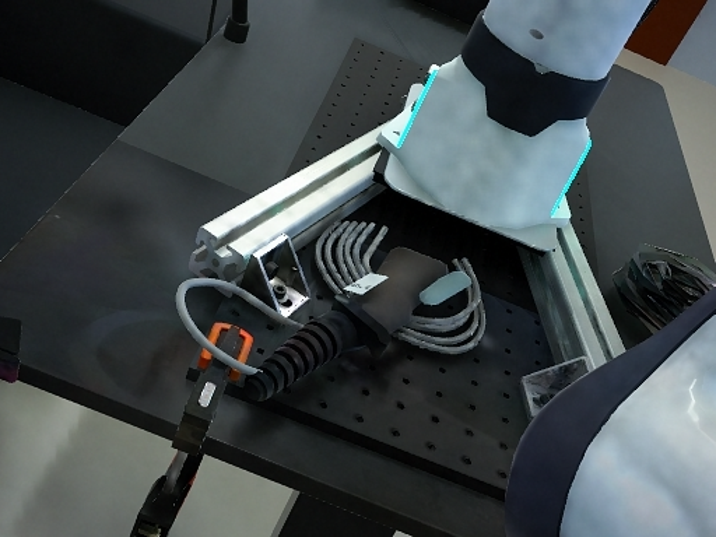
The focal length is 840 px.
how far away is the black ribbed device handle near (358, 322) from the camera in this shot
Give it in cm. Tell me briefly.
Roughly 55.4 cm.
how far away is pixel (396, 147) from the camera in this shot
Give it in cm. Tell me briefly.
Roughly 73.8 cm.
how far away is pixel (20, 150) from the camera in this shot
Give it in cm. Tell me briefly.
Roughly 152.2 cm.
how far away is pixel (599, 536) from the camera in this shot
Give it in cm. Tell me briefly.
Roughly 27.7 cm.
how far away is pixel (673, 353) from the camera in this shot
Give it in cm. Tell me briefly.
Roughly 31.3 cm.
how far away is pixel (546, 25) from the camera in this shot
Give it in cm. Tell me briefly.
Roughly 62.0 cm.
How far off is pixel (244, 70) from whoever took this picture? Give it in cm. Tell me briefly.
About 88.4 cm.
